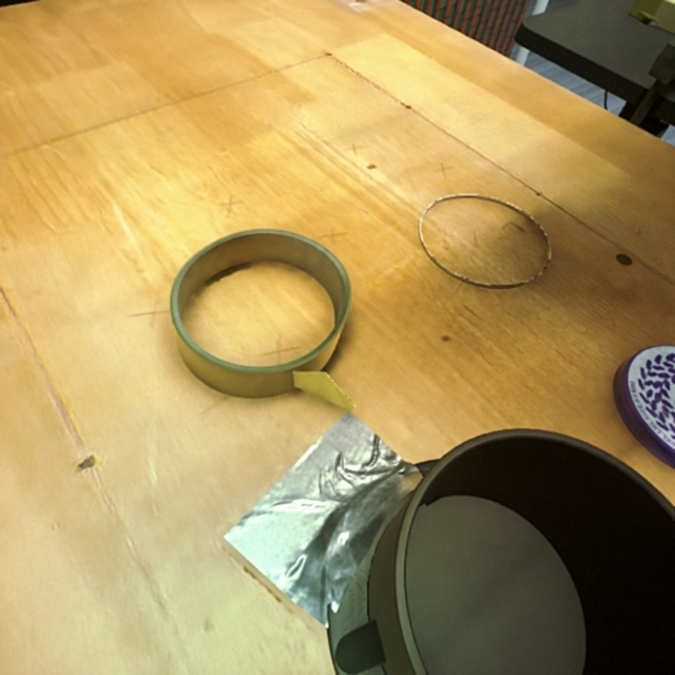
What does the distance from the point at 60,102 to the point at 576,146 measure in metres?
0.381

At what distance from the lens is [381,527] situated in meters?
0.164

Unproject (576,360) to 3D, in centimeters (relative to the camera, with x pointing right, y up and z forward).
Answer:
(12.0, -1.1, 22.4)

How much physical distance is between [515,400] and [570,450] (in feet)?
0.274

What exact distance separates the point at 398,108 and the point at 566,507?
1.025ft

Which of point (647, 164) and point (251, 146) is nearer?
point (251, 146)

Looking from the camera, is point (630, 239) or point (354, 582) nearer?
point (354, 582)

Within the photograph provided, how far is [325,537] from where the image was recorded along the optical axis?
167mm

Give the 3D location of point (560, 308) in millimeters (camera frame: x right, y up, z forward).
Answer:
(121, 16, 243)

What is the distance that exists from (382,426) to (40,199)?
0.782 ft

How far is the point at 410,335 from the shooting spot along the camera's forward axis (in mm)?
226

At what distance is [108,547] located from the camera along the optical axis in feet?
0.532

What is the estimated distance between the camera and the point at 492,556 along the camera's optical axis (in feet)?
0.543

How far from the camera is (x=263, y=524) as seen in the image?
17.0cm

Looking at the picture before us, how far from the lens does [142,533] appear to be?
166mm

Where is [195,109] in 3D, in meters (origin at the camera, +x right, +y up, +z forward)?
(-0.105, 0.169, 0.330)

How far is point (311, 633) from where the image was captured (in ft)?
0.497

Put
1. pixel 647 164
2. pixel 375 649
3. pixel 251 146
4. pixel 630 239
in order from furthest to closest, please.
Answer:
pixel 647 164 > pixel 251 146 > pixel 630 239 > pixel 375 649

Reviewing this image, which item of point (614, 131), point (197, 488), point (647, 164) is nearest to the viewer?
point (197, 488)

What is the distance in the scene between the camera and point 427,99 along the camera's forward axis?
362 mm

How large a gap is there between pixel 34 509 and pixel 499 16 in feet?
5.172

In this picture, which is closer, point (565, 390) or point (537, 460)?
point (537, 460)

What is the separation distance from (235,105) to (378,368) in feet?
0.804
